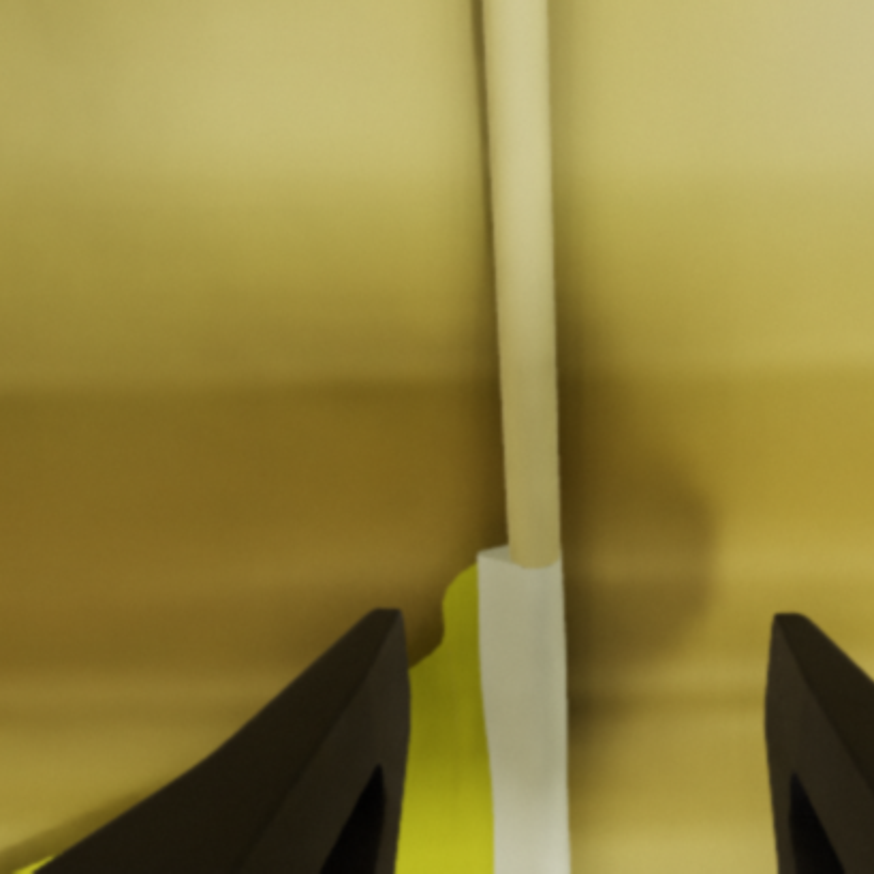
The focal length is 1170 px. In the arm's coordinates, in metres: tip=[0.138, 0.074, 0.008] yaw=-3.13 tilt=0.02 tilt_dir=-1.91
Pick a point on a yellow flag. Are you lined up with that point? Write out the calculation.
Yellow flag: at (507, 661)
Going straight down, the gripper lands at: (587, 558)
Offset right in the picture ≈ -0.009 m
Offset up in the picture ≈ -0.010 m
Picture right, in the arm's axes = (cos(yaw), sin(yaw)) = (cos(-3.13), sin(-3.13)) = (-1.000, -0.012)
Picture up, in the arm's axes = (-sin(yaw), cos(yaw)) = (0.012, -1.000)
Move = offset right · picture right + offset up · picture up = -0.009 · (-1.000, -0.012) + (-0.010) · (0.012, -1.000) = (0.009, 0.010) m
New position = tip + move = (0.138, 0.074) + (0.009, 0.010) = (0.147, 0.084) m
Length of the move = √(0.009² + 0.010²) = 0.013 m
Lined up (within 0.02 m)? 0.013 < 0.02, so yes
